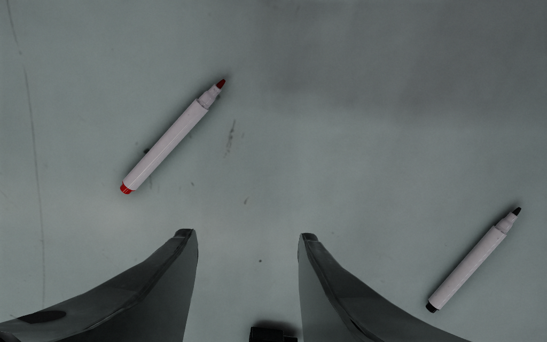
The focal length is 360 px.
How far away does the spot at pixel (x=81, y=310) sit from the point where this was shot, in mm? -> The spot at pixel (x=81, y=310) sits about 70 millimeters away.
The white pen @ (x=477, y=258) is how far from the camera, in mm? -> Roughly 229 millimeters from the viewpoint.
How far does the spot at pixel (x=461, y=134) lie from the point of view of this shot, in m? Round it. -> Estimated at 0.21 meters.
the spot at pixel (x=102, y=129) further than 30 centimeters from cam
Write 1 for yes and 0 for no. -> 0
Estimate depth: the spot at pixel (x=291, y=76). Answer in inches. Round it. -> About 8 inches.
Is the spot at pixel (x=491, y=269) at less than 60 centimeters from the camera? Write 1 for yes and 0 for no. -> 1
